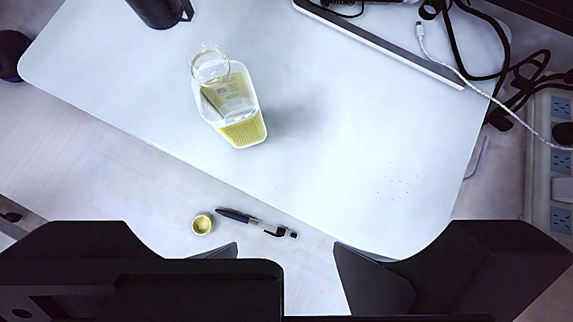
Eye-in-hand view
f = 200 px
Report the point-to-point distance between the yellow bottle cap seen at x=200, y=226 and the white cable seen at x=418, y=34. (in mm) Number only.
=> 481
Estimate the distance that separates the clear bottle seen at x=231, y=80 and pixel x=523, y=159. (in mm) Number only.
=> 512
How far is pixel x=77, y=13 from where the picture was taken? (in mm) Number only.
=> 335
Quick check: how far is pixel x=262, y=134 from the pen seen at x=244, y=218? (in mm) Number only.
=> 146
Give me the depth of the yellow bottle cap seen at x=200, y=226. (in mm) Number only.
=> 332
